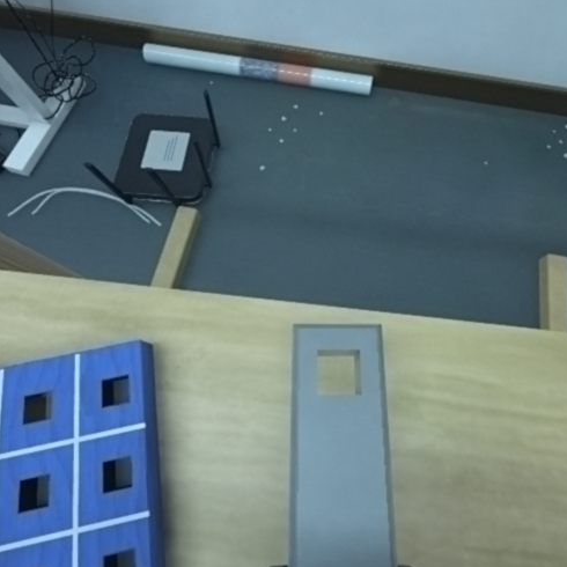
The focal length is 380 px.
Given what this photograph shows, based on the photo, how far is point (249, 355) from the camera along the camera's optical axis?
13.0cm

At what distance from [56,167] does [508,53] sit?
1.108 metres

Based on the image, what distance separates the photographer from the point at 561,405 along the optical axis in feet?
0.384

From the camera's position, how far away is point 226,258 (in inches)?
33.85

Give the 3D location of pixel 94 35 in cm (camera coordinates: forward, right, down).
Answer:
(103.9, -50.4, -70.2)

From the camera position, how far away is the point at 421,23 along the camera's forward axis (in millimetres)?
774

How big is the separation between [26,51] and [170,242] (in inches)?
30.29

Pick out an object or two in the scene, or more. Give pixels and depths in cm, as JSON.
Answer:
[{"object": "router", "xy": [184, 159], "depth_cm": 89.5}, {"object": "paper roll", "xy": [172, 58], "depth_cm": 98.5}]

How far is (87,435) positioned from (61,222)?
3.063 feet

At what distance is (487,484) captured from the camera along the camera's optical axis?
0.114m

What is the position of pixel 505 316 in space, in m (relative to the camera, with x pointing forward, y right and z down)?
(0.774, 0.483, 0.057)

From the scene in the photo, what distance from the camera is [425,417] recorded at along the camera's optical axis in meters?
0.120

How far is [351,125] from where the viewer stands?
932 mm

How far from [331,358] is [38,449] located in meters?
0.087

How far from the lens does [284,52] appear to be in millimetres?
931
